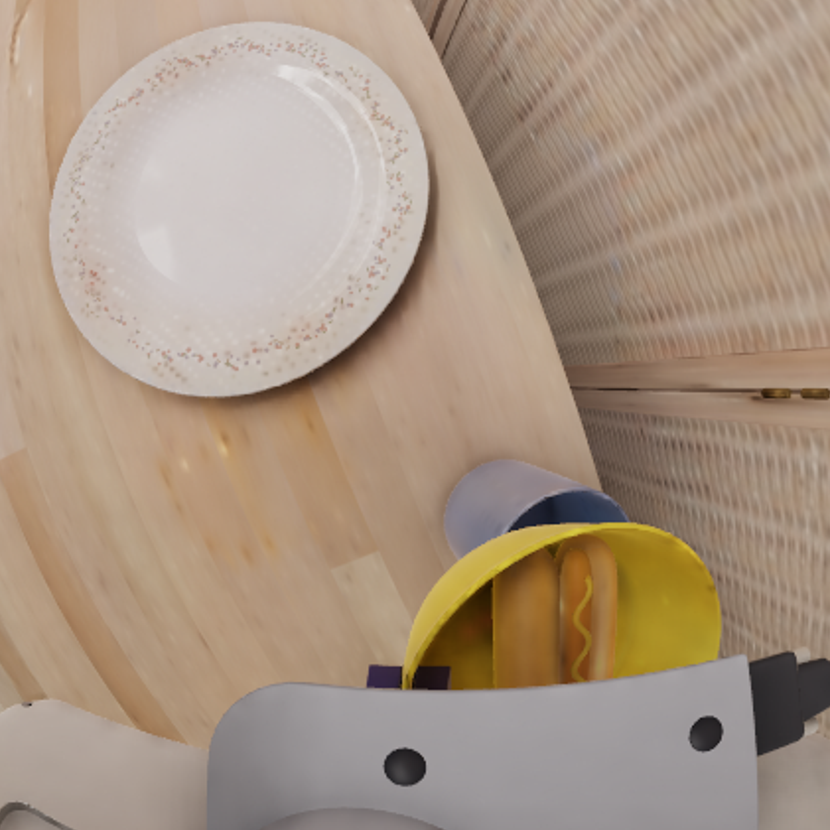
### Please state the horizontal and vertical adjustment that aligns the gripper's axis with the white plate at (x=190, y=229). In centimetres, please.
left: 15.1 / up: 20.5

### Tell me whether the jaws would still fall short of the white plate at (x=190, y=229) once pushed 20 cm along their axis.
No.

